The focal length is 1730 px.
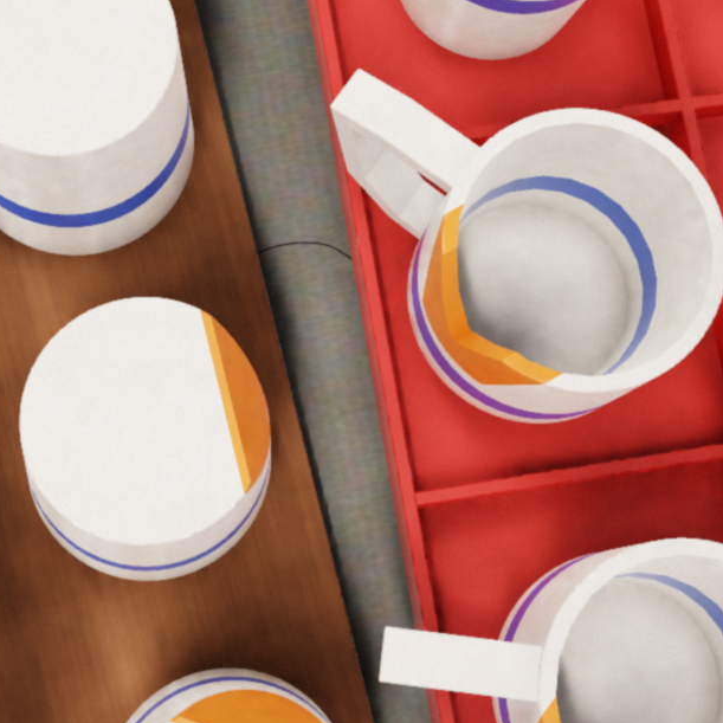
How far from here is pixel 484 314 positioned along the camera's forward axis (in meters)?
0.38

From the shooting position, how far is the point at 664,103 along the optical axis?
1.278 feet

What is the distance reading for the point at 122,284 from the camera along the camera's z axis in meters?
0.37

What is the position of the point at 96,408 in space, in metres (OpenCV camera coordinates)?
(-0.047, 0.008, 0.304)

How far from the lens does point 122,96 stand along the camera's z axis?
1.028 feet

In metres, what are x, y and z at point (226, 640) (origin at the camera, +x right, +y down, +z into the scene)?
(-0.028, 0.058, 0.365)

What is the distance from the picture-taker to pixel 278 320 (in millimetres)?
387

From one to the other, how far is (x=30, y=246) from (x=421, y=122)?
9.5cm

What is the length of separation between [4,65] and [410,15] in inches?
4.59

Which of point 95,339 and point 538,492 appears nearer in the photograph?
point 95,339

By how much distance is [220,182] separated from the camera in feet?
1.25

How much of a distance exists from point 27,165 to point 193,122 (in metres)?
0.07

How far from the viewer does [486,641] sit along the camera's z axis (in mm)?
320

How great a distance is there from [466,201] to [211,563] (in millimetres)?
94

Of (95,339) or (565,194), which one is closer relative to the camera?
(95,339)

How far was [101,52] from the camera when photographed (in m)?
0.31

